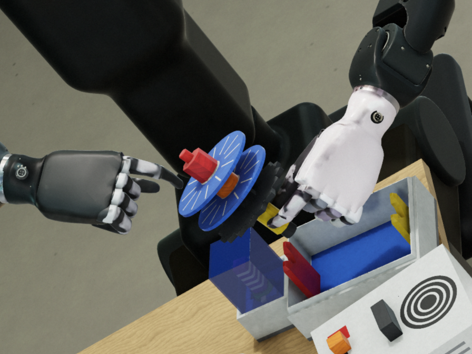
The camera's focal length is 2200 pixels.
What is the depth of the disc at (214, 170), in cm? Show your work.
Real span ≈ 11.1 cm
Opposite edges: (182, 215), (242, 132)
Span in pixels = √((242 − 182)² + (215 − 132)²) = 102 px
Depth = focal length × real span / span in pixels = 2200 × 11.1 / 102 = 239.4 cm
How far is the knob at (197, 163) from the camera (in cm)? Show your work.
Real span ≈ 4.1 cm
Opposite edges: (181, 152), (212, 173)
Span in pixels = √((212 − 181)² + (173 − 152)²) = 37 px
Depth = focal length × real span / span in pixels = 2200 × 4.1 / 37 = 243.8 cm
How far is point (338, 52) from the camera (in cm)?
420.4
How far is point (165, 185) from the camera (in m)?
4.267
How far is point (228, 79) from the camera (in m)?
2.888
